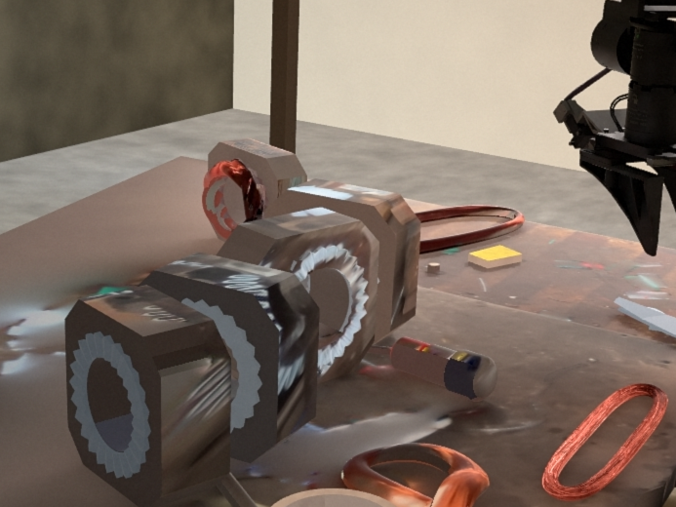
camera to the tape roll at (342, 500) distance pls
Tell me briefly. -> 85.6 centimeters.
From where this photo was taken, how far away is the spot at pixel (644, 431)? Tell me briefly. -> Around 100.2 centimeters.
Where along the depth axis is the small yellow block at (498, 253), counting from the camera? Tell me briefly. -> Maybe 143.1 centimeters.
From where this photo was taken, how far away is the octagonal block at (162, 381)? Tell me briefly. -> 82.5 centimeters or so.
Out of the spot at pixel (257, 247) and the spot at pixel (669, 141), which is closer in? Tell me briefly. -> That would be the spot at pixel (257, 247).
